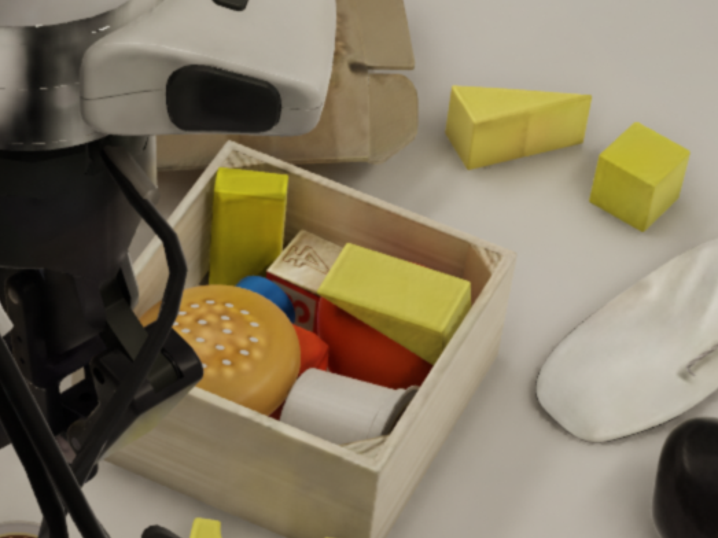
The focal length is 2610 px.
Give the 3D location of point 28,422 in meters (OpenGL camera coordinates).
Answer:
(-0.067, -0.031, -0.529)

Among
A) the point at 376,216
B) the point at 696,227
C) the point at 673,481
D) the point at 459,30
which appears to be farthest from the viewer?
the point at 459,30

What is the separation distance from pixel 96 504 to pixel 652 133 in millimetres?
308

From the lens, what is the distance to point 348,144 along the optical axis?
112.7 centimetres

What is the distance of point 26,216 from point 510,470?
361 mm

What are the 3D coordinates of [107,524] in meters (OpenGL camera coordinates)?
(-0.098, -0.100, -1.021)

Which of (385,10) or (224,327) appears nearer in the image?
(224,327)

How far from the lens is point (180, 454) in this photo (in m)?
1.02

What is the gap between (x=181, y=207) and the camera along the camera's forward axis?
1057mm

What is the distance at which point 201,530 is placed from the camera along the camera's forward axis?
985mm

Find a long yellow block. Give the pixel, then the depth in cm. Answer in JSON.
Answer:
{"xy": [418, 291], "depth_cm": 103.8}

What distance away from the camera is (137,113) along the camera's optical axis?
0.71 metres

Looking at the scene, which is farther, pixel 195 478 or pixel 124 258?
pixel 195 478

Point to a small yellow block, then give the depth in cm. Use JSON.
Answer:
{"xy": [647, 179], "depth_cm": 113.7}

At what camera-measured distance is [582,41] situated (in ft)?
4.07

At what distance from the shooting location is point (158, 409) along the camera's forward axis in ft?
2.59

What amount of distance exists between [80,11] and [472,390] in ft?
1.40

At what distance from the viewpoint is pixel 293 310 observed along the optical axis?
1.07 meters

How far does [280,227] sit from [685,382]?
0.596 feet
